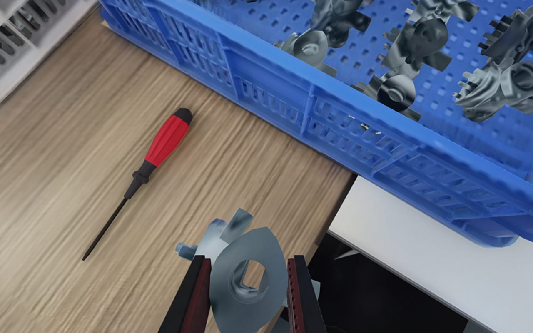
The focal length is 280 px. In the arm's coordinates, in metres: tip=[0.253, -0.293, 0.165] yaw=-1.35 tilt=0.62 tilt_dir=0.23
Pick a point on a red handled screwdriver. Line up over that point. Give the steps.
Red handled screwdriver: pixel (171, 126)
Going straight down, the gripper lands at: (260, 259)
Gap right in the image ~ -0.104 m
Gap up in the image ~ 0.149 m
Image right, in the arm's axes = (cos(yaw), sin(yaw)) = (cos(-1.35), sin(-1.35)) = (0.219, -0.976)
Image up, in the arm's axes = (-sin(yaw), cos(yaw)) = (0.976, 0.219)
Move = gap right * image right + gap up * image up = -0.104 * (0.219, -0.976) + 0.149 * (0.976, 0.219) = (0.123, 0.134) m
New position = tip + move = (0.253, -0.293) + (0.123, 0.134) = (0.376, -0.159) m
Length of the move = sqrt(0.123**2 + 0.134**2) = 0.182 m
Lined up already (within 0.02 m)? 0.182 >= 0.02, so no
